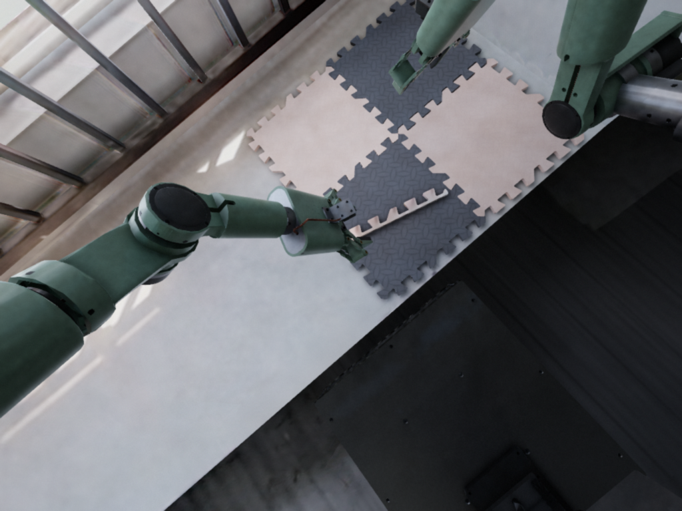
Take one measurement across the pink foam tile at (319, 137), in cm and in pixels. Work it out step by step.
True size ~ 28.4 cm
Endpoints: (280, 172), (364, 98)
Size in the image = sqrt((364 - 280)**2 + (172 - 98)**2) = 112 px
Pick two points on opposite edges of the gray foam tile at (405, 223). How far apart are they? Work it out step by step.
True size ~ 29.5 cm
Endpoints: (355, 165), (436, 259)
Size in the image = sqrt((436 - 355)**2 + (259 - 165)**2) = 124 px
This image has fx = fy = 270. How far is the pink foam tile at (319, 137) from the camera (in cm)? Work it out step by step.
Depth = focal length * true size / size in the image = 270 * 28.4 / 112 = 68.5 cm
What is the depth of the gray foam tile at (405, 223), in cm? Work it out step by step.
Depth = focal length * true size / size in the image = 270 * 29.5 / 124 = 64.2 cm
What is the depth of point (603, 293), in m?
1.01
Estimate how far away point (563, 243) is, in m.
1.06
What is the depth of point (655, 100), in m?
0.32
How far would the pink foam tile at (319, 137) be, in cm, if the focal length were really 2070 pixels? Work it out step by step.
Depth = focal length * true size / size in the image = 2070 * 28.4 / 112 = 524.9 cm
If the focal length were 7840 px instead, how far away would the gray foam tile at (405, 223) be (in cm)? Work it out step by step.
Depth = focal length * true size / size in the image = 7840 * 29.5 / 124 = 1865.2 cm
